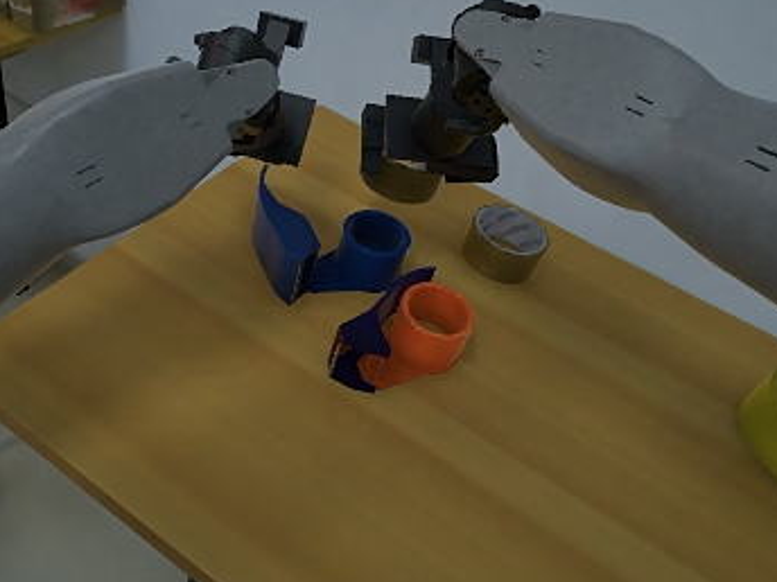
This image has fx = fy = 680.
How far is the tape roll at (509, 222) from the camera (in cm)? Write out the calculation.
Physical span ≈ 8.8 cm
Opposite edges: (467, 225), (539, 261)
Apparent span = √((539 - 467)² + (261 - 225)²) = 80 px
Depth = focal length · physical span / apparent span = 680 · 8.8 / 80 = 74.8 cm
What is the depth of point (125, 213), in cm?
43.4
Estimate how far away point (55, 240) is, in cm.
41.7
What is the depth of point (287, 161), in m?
0.631
